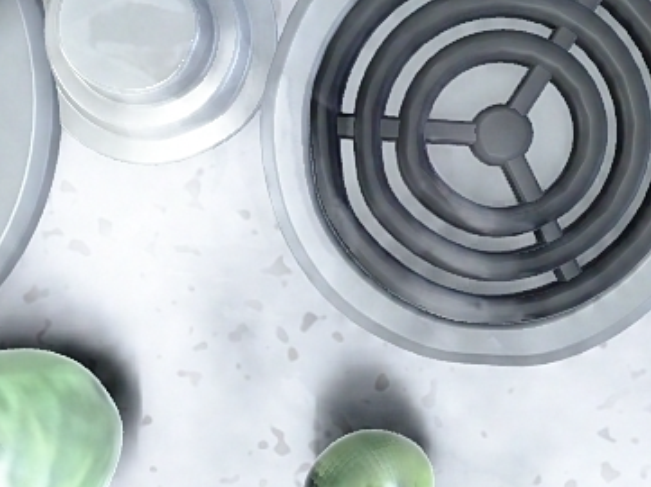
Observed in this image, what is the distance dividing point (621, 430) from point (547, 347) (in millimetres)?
35

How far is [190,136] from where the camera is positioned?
20.2 centimetres

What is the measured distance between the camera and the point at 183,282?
208mm

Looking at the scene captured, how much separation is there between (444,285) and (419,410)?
0.122ft

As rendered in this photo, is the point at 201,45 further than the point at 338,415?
No

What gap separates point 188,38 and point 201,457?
4.41 inches

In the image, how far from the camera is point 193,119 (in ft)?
0.649

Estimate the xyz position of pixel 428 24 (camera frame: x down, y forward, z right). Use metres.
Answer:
(-0.053, 0.184, 0.025)

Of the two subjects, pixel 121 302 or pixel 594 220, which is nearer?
pixel 594 220

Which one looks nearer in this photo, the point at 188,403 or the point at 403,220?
the point at 403,220

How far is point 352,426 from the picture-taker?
8.19 inches

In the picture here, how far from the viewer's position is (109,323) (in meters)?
0.211

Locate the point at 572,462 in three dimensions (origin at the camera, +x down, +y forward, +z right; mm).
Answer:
(61, 204, 68)

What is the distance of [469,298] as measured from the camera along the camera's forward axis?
0.189 metres

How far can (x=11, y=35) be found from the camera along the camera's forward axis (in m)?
0.198

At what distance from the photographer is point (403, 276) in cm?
18.9

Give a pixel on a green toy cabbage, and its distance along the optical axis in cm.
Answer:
(51,446), 17.0 cm
